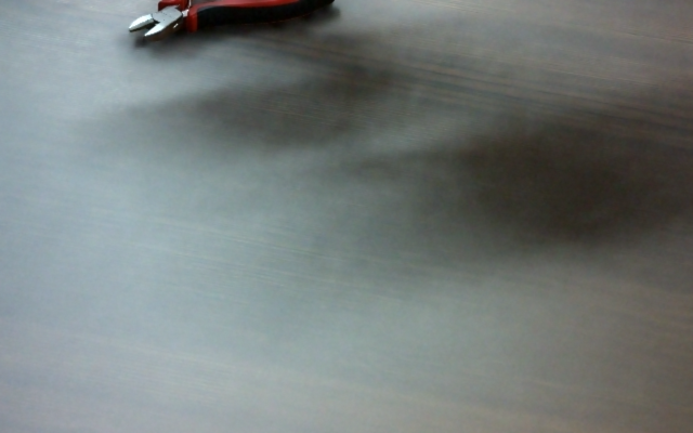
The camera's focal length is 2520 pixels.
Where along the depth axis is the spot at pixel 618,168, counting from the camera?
1.155 meters
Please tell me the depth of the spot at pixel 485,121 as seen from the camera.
1.186 meters
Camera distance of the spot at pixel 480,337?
1.033 meters
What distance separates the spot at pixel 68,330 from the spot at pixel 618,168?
0.281 meters
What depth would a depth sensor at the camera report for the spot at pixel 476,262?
1.081 meters
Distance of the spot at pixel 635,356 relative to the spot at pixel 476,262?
0.090 meters
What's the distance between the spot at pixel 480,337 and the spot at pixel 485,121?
0.180 meters
